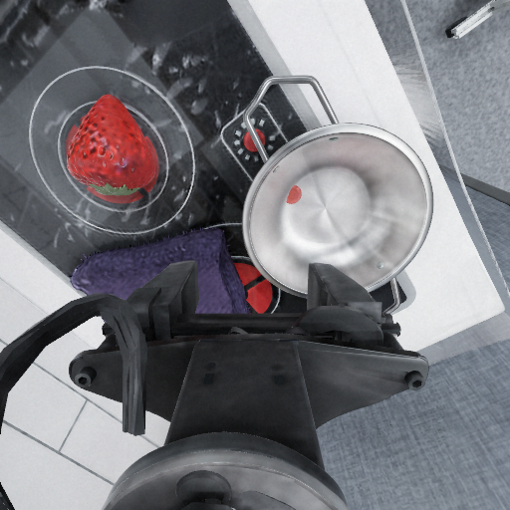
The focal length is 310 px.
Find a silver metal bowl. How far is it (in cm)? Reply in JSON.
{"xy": [379, 226], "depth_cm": 18.7}
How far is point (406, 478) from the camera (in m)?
0.26
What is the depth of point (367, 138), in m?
0.15
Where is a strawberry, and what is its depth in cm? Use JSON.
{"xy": [106, 152], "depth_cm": 13.8}
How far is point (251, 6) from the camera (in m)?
0.14
